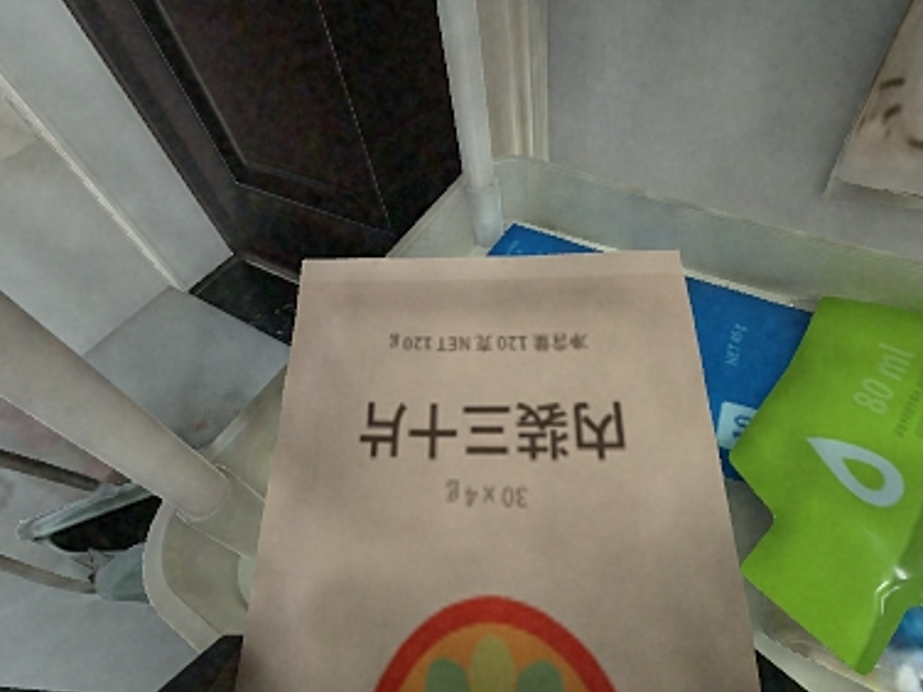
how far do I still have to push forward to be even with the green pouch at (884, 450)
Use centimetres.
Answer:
Close to 7.3 centimetres.
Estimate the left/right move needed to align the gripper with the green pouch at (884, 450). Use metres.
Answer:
I'd say 0.137 metres right.
